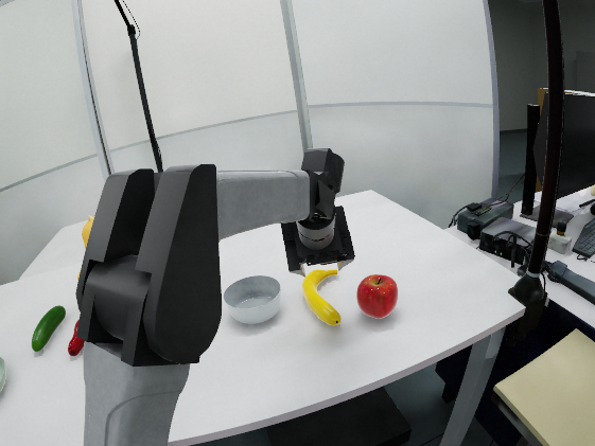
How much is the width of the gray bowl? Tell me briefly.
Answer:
Approximately 108 millimeters.
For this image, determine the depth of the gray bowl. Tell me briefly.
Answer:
Estimated at 746 millimeters.
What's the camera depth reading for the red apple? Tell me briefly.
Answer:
Estimated at 588 millimeters.
